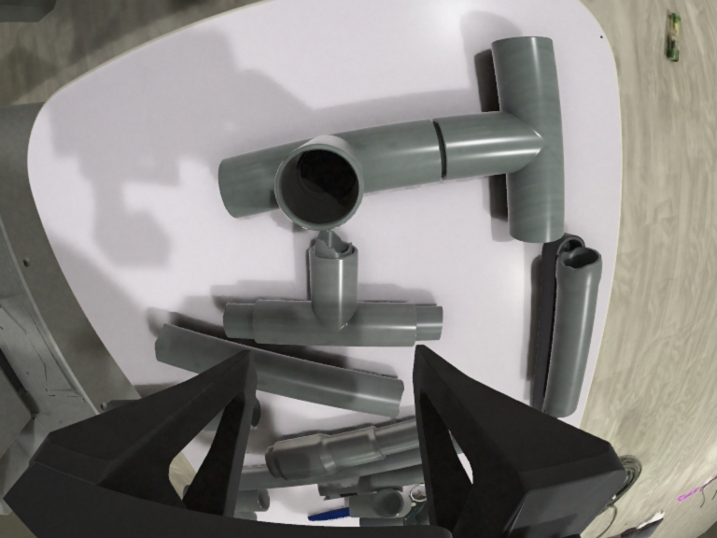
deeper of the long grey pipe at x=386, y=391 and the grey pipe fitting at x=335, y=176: the long grey pipe
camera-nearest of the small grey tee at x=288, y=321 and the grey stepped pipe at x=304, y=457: the small grey tee
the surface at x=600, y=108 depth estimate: 6.7 inches
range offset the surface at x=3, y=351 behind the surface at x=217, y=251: 2.6 inches
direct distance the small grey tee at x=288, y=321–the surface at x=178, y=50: 6.5 inches
